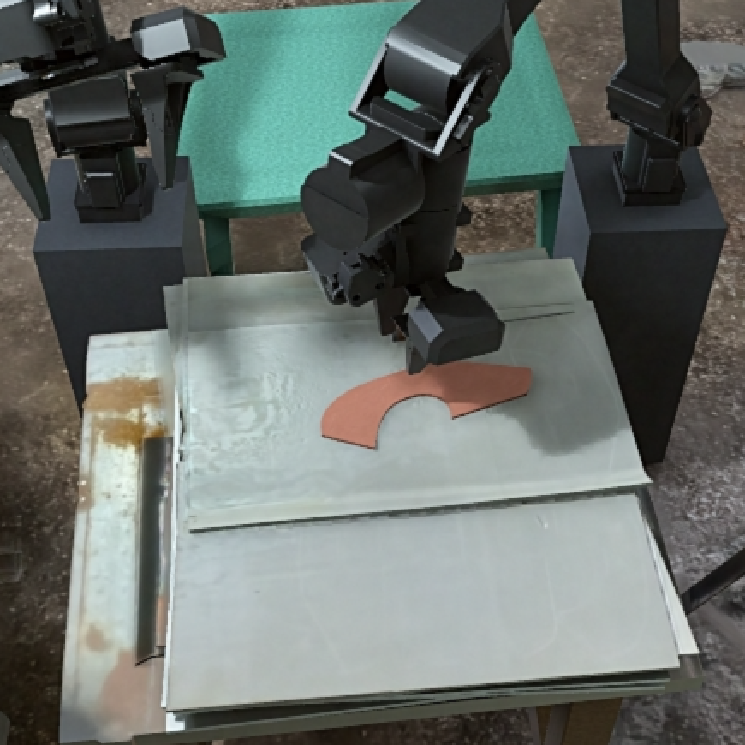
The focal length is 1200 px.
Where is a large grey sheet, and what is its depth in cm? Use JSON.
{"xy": [555, 617], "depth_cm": 84.8}
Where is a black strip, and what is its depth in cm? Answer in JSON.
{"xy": [154, 451], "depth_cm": 97.7}
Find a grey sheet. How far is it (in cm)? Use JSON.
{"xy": [509, 447], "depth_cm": 94.4}
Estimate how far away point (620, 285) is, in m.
1.244
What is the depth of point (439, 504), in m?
0.901
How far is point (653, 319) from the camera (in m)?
1.287
